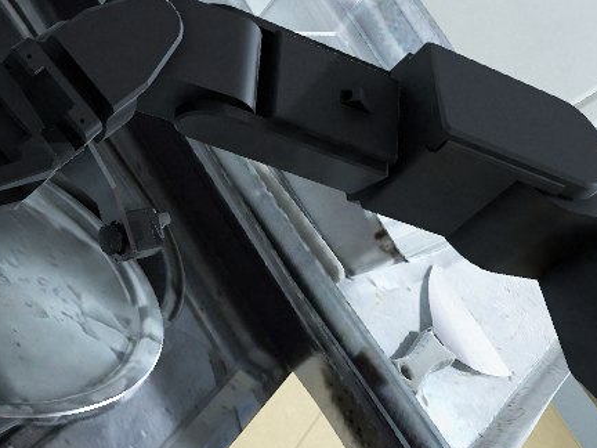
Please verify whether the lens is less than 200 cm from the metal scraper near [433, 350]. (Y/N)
Y

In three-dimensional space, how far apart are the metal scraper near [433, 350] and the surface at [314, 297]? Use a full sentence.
Measured in 3D, the distance from the metal scraper near [433, 350] to the surface at [314, 297] is 13.7 cm.

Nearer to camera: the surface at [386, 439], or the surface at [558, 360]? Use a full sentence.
Looking at the surface at [386, 439] and the surface at [558, 360], what sits nearer the lens is the surface at [386, 439].

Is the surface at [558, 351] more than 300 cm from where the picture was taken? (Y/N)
N

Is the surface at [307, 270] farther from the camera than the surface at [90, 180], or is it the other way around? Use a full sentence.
Between the surface at [307, 270] and the surface at [90, 180], the more distant from the lens is the surface at [307, 270].

